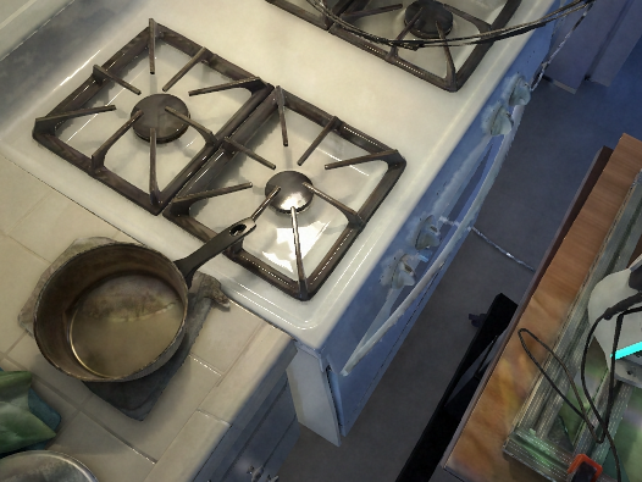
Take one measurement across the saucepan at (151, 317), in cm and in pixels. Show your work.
Physical span ≈ 14.3 cm
Edge pixels: (138, 244), (160, 367)
Span in pixels = √((160 - 138)² + (367 - 244)²) = 125 px
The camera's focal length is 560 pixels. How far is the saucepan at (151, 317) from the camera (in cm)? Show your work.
Depth = focal length × physical span / span in pixels = 560 × 14.3 / 125 = 64.1 cm
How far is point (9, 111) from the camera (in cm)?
77.4
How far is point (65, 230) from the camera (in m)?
0.712
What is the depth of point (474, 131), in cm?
85.1
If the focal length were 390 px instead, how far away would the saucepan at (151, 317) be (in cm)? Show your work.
Depth = focal length × physical span / span in pixels = 390 × 14.3 / 125 = 44.6 cm
